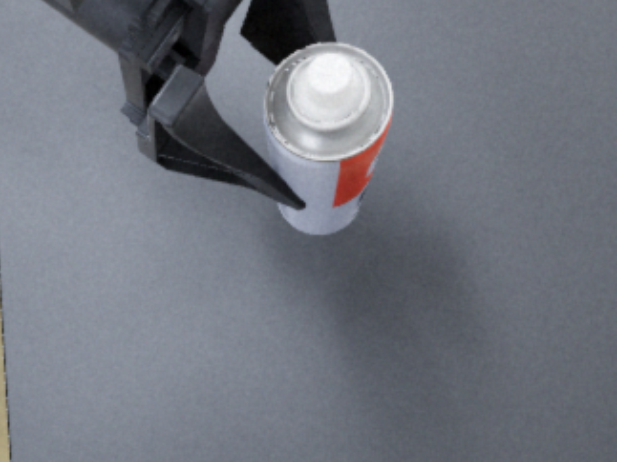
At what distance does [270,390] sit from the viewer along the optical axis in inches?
15.81

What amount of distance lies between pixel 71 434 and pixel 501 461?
28.8 cm

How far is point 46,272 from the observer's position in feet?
1.374

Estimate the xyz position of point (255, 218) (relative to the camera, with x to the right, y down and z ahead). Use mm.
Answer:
(-41, -9, 428)

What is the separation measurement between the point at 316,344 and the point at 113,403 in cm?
15.0

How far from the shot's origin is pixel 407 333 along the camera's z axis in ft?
1.348

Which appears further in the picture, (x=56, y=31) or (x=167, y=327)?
(x=56, y=31)

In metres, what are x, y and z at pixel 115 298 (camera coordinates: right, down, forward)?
(-0.144, 0.051, 0.415)

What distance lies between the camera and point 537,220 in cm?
42.8

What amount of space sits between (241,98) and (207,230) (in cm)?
10.7

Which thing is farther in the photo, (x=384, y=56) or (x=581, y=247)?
(x=384, y=56)

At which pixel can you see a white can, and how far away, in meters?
[310, 123], 0.225 meters

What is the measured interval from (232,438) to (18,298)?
0.192 metres

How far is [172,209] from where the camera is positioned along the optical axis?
1.410 feet

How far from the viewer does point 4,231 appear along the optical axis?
42.6cm

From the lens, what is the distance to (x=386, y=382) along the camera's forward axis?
404 millimetres

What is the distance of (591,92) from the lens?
448 millimetres

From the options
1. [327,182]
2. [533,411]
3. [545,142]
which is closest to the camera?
[327,182]
